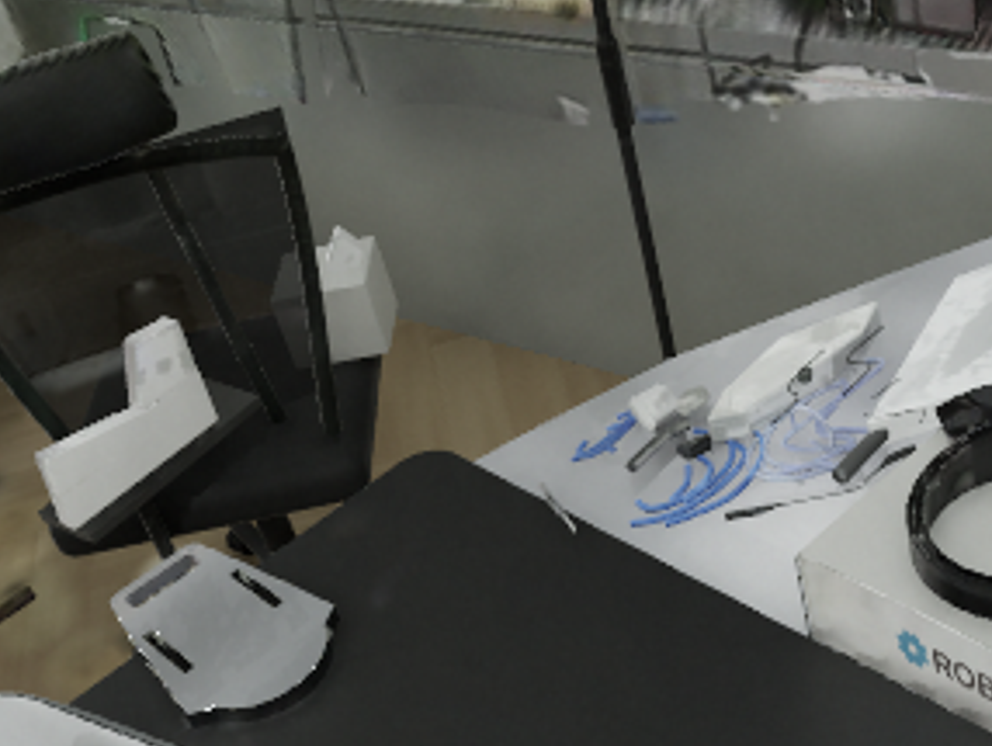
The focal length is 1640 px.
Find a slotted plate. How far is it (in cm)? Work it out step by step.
Location: (279, 671)
Endpoints: (159, 682), (290, 586)
Apparent span = √((290 − 159)² + (682 − 586)²) = 162 px
True span ≈ 16.4 cm
Depth = focal length × true span ÷ apparent span = 1640 × 16.4 ÷ 162 = 166.0 cm
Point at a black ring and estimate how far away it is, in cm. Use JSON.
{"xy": [986, 414], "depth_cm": 147.3}
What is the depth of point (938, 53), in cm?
228.8
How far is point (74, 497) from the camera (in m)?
2.132
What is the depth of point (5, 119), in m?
2.034
